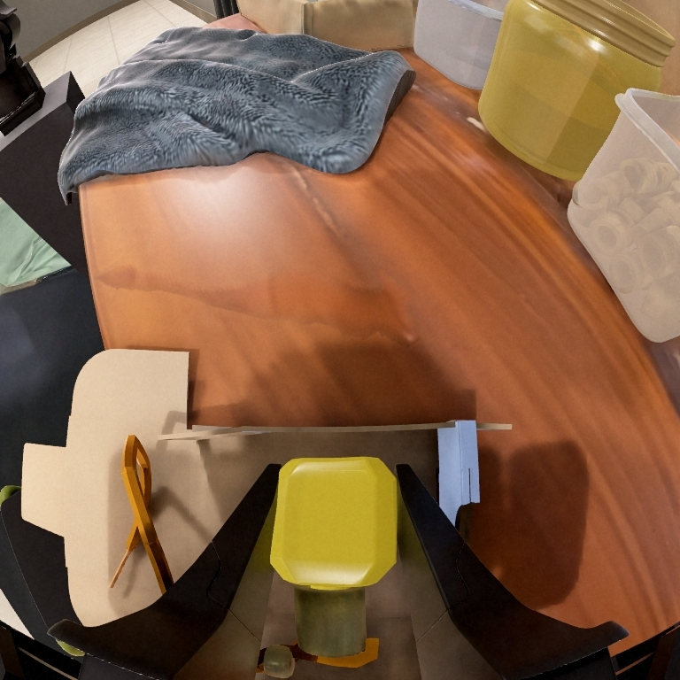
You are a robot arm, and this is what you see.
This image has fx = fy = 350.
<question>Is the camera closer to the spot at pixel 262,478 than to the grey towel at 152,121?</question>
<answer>Yes</answer>
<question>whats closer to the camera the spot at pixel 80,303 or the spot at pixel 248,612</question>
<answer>The spot at pixel 248,612</answer>
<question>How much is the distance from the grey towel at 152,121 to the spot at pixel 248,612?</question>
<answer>10.0 in</answer>
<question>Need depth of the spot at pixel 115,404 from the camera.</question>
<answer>4.8 in</answer>
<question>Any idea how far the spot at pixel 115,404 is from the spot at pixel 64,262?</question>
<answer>37.7 in</answer>
